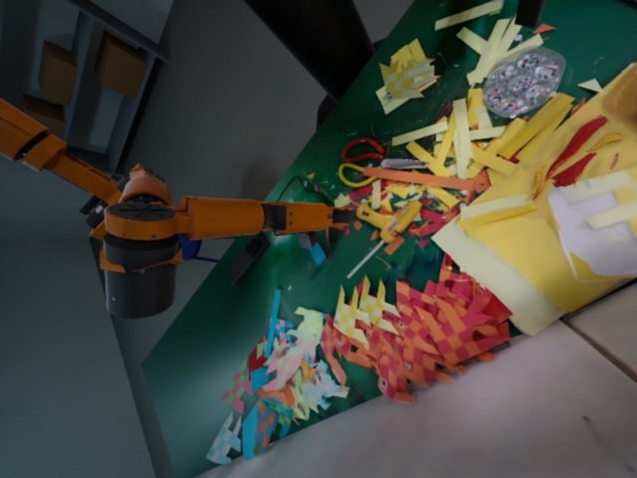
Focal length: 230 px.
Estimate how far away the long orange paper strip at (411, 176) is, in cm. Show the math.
True size ≈ 21.0 cm
Endpoints: (364, 170), (472, 185)
Size in pixels = √((472 - 364)² + (185 - 170)²) = 109 px
Distance from the camera = focal length · true size / size in pixels = 230 · 21.0 / 109 = 44.3 cm
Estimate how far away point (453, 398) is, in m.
0.333
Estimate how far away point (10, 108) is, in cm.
31.4
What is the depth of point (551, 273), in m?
0.356
